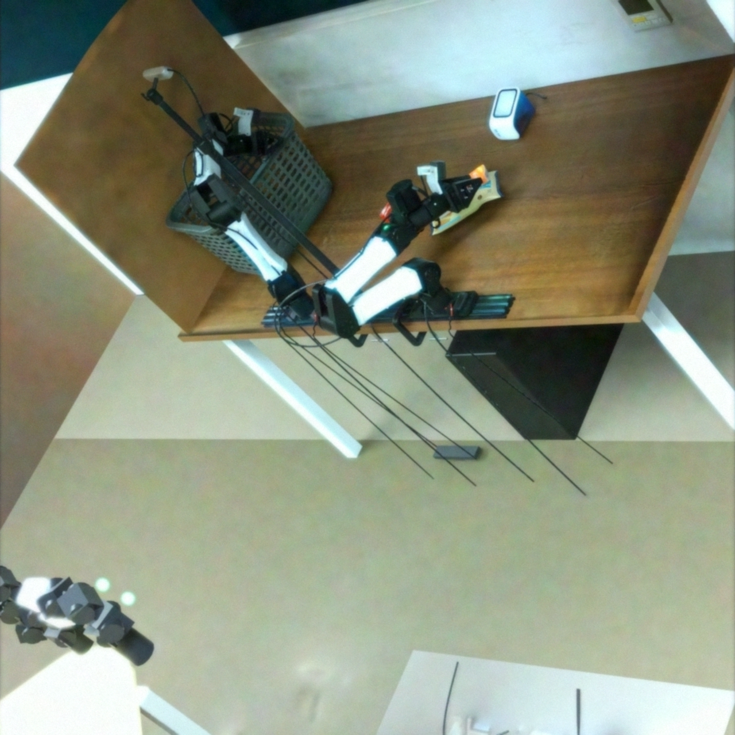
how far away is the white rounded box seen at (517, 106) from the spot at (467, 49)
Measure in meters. 0.24 m
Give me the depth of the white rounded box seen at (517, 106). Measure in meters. 4.47 m
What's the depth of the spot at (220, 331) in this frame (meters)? 4.85 m
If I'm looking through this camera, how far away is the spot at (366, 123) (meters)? 5.06 m
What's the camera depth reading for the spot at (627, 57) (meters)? 4.33 m
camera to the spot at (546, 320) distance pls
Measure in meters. 3.97 m
